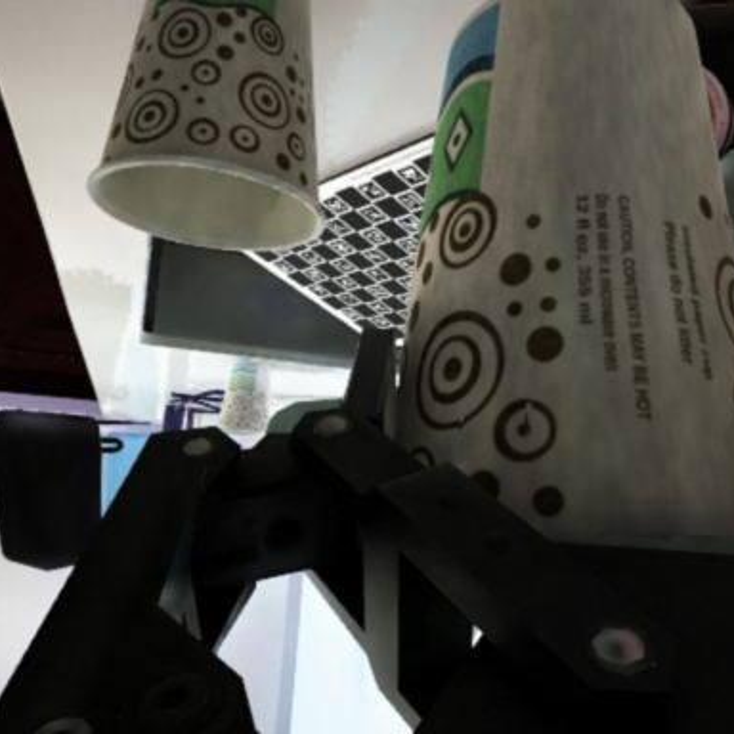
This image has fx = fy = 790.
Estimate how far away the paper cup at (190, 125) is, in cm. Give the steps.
Physical size ≈ 7.3 cm
Edges: (110, 125), (315, 125)
Apparent size = 315 - 110 = 205 px
Distance from the camera = focal length * physical size / apparent size = 790 * 7.3 / 205 = 28.1 cm
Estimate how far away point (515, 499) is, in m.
0.123
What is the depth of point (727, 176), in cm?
34.4
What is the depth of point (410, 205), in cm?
53.7
